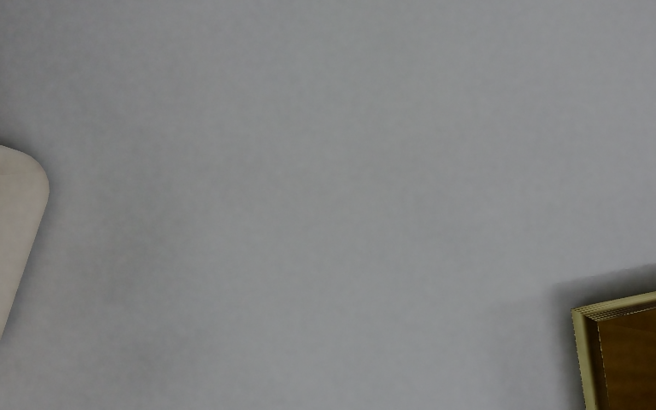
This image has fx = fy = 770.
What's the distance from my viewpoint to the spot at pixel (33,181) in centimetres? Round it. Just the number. 25
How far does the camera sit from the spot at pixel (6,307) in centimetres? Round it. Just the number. 26
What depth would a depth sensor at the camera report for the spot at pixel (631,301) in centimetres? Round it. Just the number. 29
